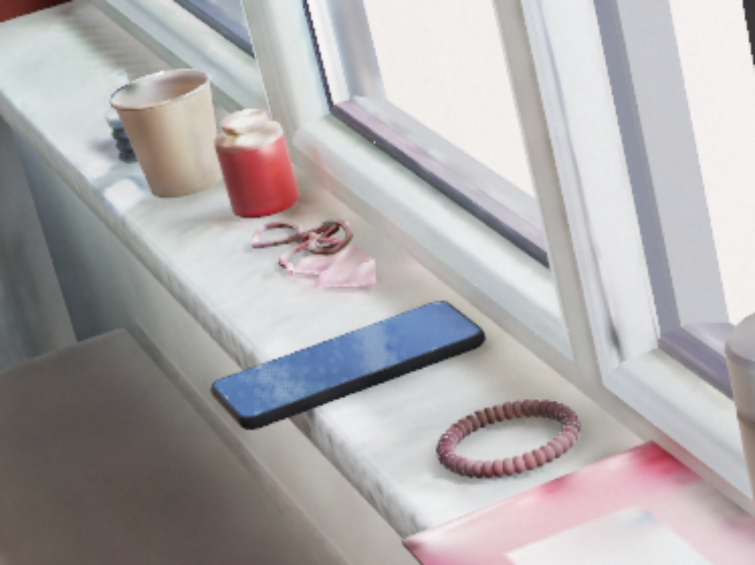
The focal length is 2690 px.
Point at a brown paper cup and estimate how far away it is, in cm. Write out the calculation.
Location: (182, 146)
Edges: (127, 138), (215, 129)
Apparent span = √((215 − 127)² + (138 − 129)²) = 88 px
Real span ≈ 6.5 cm
Distance from the camera = focal length × real span ÷ apparent span = 2690 × 6.5 ÷ 88 = 198.7 cm
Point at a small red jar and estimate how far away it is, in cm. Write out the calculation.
Location: (245, 174)
Edges: (251, 149), (268, 215)
Apparent span = √((268 − 251)² + (215 − 149)²) = 68 px
Real span ≈ 5.0 cm
Distance from the camera = focal length × real span ÷ apparent span = 2690 × 5.0 ÷ 68 = 197.8 cm
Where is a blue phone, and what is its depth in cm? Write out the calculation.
Location: (404, 350)
Edges: (224, 409), (470, 319)
Apparent span = √((470 − 224)² + (409 − 319)²) = 262 px
Real span ≈ 16.3 cm
Distance from the camera = focal length × real span ÷ apparent span = 2690 × 16.3 ÷ 262 = 167.4 cm
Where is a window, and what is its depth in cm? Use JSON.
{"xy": [540, 154], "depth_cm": 149.3}
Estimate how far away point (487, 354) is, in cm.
165.1
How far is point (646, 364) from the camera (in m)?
1.503
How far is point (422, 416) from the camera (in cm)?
158.8
